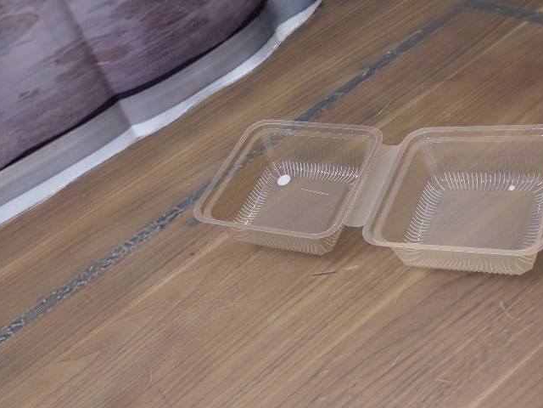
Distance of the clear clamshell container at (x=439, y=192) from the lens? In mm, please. Depth: 588 millimeters.
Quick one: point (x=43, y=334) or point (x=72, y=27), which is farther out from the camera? Point (x=72, y=27) is further.
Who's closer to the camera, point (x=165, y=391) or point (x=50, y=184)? Pretty sure it's point (x=165, y=391).
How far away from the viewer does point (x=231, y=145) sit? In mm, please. About 773 millimeters from the camera.
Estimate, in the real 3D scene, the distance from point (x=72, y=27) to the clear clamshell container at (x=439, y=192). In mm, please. Just about 432 millimeters.
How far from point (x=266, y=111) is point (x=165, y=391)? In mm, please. 366 millimeters
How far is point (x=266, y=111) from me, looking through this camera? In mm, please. 802 millimeters, roughly.
